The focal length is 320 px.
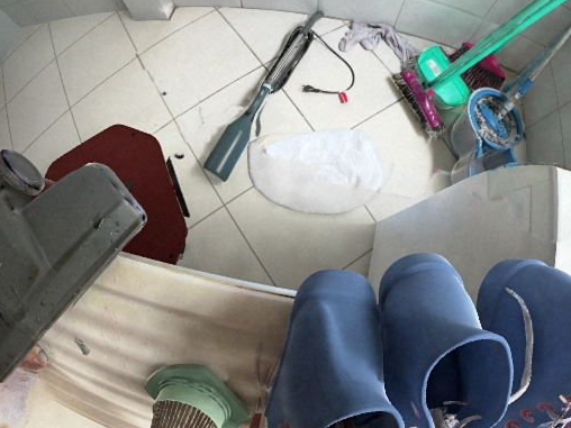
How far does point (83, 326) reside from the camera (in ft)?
0.835

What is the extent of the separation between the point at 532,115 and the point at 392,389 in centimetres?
147.7

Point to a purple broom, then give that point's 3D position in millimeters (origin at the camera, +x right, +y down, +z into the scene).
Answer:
(422, 109), at (512, -393, 1077)

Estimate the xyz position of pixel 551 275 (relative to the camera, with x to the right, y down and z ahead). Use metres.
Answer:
(0.184, 0.043, 0.164)

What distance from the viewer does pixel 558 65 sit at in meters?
0.860

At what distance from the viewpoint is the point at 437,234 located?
0.542 meters

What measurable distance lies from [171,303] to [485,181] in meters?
0.429

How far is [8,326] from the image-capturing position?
0.195 metres

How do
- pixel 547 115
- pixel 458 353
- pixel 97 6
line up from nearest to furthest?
pixel 458 353 → pixel 547 115 → pixel 97 6

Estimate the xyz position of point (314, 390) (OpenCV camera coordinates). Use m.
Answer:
(0.012, 0.078, 0.126)

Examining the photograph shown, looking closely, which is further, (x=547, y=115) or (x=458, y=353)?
(x=547, y=115)

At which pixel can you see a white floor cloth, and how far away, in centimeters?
(286, 169), 109.6 centimeters

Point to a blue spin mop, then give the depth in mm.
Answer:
(500, 119), 953 mm

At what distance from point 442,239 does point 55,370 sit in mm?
627

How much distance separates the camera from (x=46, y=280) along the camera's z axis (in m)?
0.203

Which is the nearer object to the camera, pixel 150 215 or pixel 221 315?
pixel 221 315

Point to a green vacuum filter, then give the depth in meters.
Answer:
(199,394), 0.236 meters

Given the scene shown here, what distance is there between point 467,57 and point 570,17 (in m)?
0.621

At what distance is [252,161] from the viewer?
112.6 centimetres

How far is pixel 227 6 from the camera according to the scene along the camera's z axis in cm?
123.3

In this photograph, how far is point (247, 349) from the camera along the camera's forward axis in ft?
0.772
